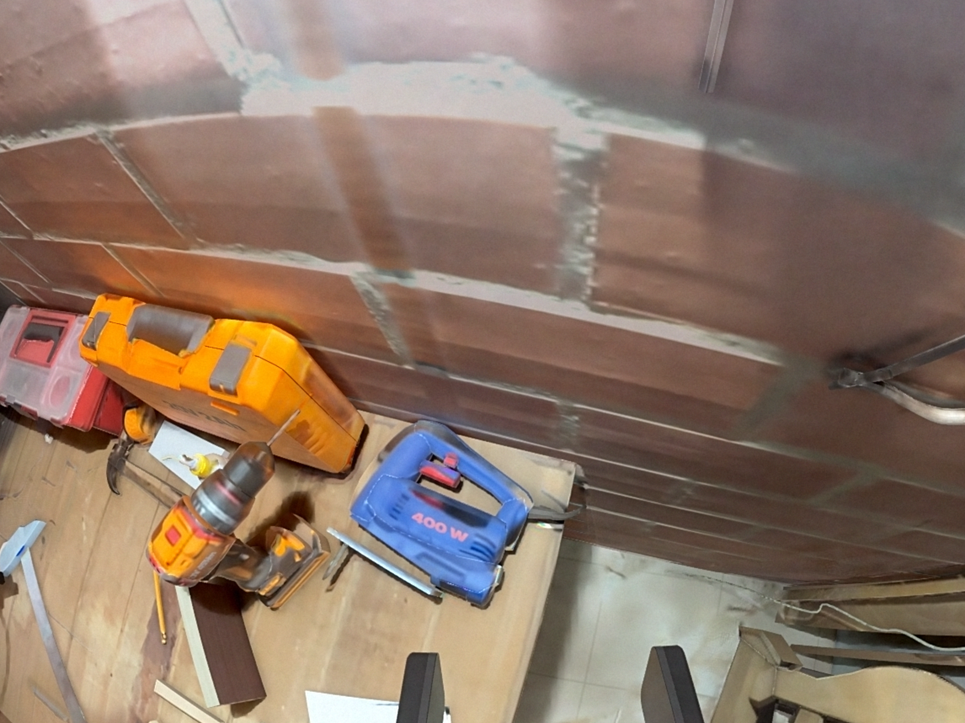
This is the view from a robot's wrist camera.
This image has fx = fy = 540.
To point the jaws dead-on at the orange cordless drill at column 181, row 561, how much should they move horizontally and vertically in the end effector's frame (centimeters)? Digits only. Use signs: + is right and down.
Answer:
[-31.2, 18.4]
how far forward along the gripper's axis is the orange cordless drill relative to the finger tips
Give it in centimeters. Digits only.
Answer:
24.3
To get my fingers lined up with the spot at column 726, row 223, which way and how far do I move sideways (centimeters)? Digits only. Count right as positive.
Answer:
8.9
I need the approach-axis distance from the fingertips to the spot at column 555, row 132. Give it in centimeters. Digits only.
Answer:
14.3
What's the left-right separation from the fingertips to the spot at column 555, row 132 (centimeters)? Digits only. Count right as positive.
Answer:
1.0
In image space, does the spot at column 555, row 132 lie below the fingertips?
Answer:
no
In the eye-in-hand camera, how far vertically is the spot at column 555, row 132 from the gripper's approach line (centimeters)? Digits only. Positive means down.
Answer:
-13.3
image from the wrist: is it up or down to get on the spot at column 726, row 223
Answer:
up
